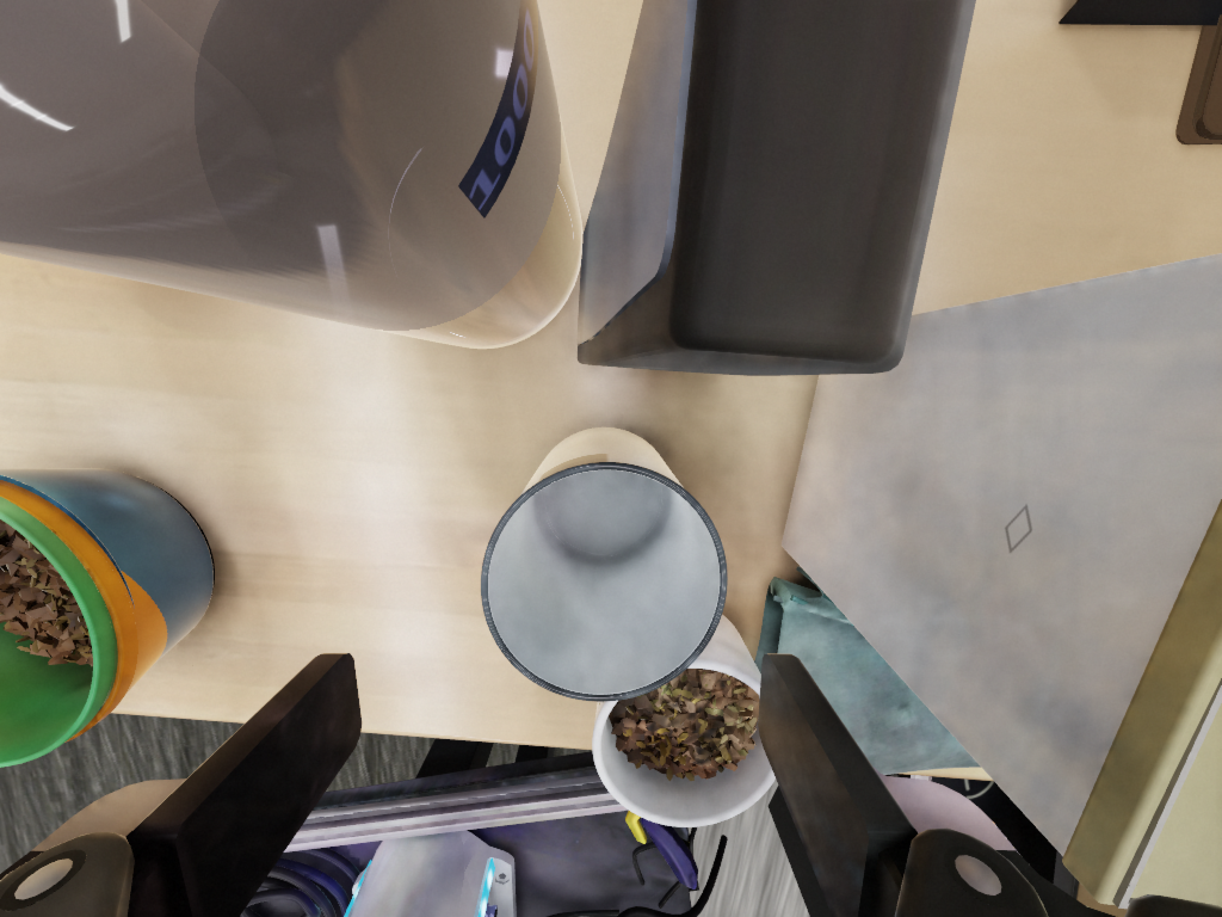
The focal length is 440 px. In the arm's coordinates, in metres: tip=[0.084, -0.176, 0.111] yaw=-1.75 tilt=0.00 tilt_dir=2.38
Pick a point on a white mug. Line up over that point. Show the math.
White mug: pixel (562, 578)
Where the gripper would land: (589, 510)
Offset right in the picture ≈ -0.012 m
Offset up in the picture ≈ -0.024 m
Picture right, in the arm's axes = (cos(yaw), sin(yaw)) = (cos(-1.75), sin(-1.75)) = (-0.178, -0.984)
Picture up, in the arm's axes = (-sin(yaw), cos(yaw)) = (0.984, -0.178)
Move = offset right * picture right + offset up * picture up = -0.012 * (-0.178, -0.984) + (-0.024) * (0.984, -0.178) = (-0.021, 0.016) m
Goal = tip + move = (0.084, -0.176) + (-0.021, 0.016) = (0.063, -0.160) m
Distance to move = sqrt((-0.021)^2 + 0.016^2) = 0.026 m
Lined up before the move (within 0.02 m)? 0.026 >= 0.02, so no
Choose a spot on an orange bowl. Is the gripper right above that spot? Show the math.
Orange bowl: pixel (148, 622)
Where the gripper would land: (589, 510)
Offset right in the picture ≈ -0.185 m
Offset up in the picture ≈ -0.037 m
Picture right, in the arm's axes = (cos(yaw), sin(yaw)) = (cos(-1.75), sin(-1.75)) = (-0.178, -0.984)
Picture up, in the arm's axes = (-sin(yaw), cos(yaw)) = (0.984, -0.178)
Move = offset right * picture right + offset up * picture up = -0.185 * (-0.178, -0.984) + (-0.037) * (0.984, -0.178) = (-0.003, 0.189) m
Goal = tip + move = (0.084, -0.176) + (-0.003, 0.189) = (0.081, 0.013) m
Distance to move = sqrt((-0.003)^2 + 0.189^2) = 0.189 m
Lined up (within 0.02 m)? 0.189 >= 0.02, so no
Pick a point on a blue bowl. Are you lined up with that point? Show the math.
Blue bowl: pixel (113, 499)
Where the gripper would land: (589, 510)
Offset right in the picture ≈ -0.207 m
Offset up in the picture ≈ 0.012 m
Picture right, in the arm's axes = (cos(yaw), sin(yaw)) = (cos(-1.75), sin(-1.75)) = (-0.178, -0.984)
Picture up, in the arm's axes = (-sin(yaw), cos(yaw)) = (0.984, -0.178)
Move = offset right * picture right + offset up * picture up = -0.207 * (-0.178, -0.984) + 0.012 * (0.984, -0.178) = (0.049, 0.202) m
Goal = tip + move = (0.084, -0.176) + (0.049, 0.202) = (0.133, 0.026) m
Distance to move = sqrt(0.049^2 + 0.202^2) = 0.208 m
Lined up (within 0.02 m)? 0.208 >= 0.02, so no
